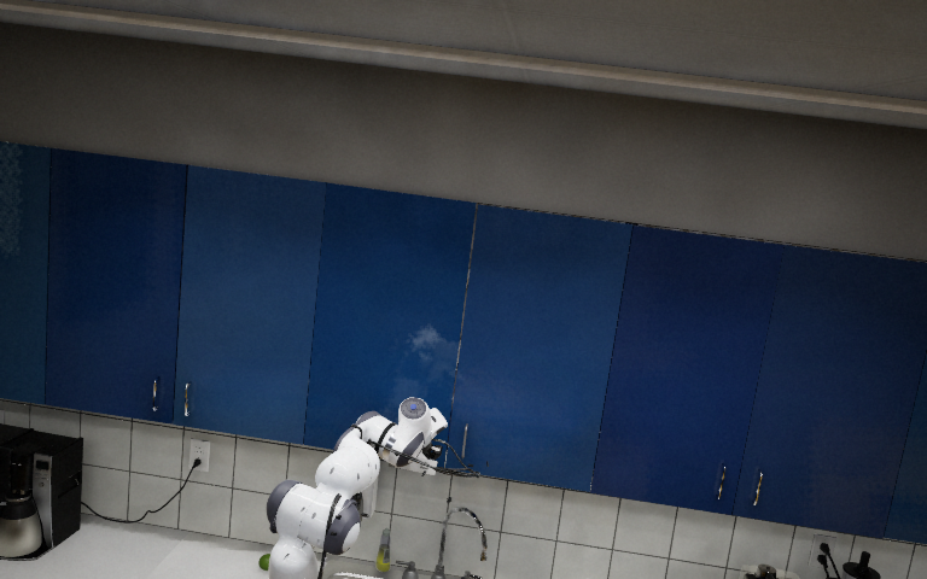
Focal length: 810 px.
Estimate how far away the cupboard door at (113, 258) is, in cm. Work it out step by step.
Physical size: about 82.8 cm
Edges: (104, 413), (120, 156)
Size in pixels = sqrt((120 - 104)^2 + (413 - 156)^2) = 257 px
Distance = focal length * physical size / size in pixels = 810 * 82.8 / 257 = 261.0 cm
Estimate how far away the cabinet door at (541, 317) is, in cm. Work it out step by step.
Physical size: about 82.9 cm
Edges: (520, 481), (555, 214)
Size in pixels = sqrt((555 - 520)^2 + (481 - 214)^2) = 269 px
Distance = focal length * physical size / size in pixels = 810 * 82.9 / 269 = 249.6 cm
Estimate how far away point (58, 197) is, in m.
2.521
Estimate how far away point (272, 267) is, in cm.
248.4
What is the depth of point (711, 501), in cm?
246.0
